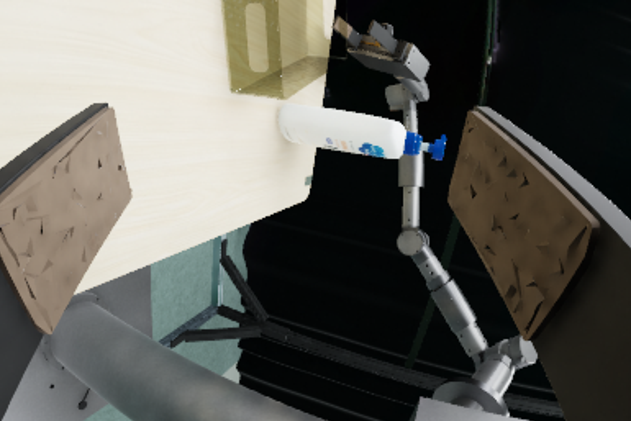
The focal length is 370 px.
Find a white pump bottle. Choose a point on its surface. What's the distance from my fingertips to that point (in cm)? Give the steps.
Where the fingertips would meet: at (290, 152), depth ~ 8.1 cm
White pump bottle: at (353, 136), depth ~ 53.9 cm
Ahead = object depth - fingertip depth = 53.9 - 8.1 = 45.8 cm
Right of the fingertips ~ 10.8 cm
Down from the fingertips ~ -8.3 cm
Total distance = sqrt(ahead**2 + right**2 + down**2) = sqrt(45.8**2 + 10.8**2 + (-8.3)**2) = 47.8 cm
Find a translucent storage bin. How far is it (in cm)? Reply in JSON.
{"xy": [258, 54], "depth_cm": 48.1}
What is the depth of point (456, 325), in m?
0.734
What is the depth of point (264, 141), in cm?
56.7
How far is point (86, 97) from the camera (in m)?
0.266
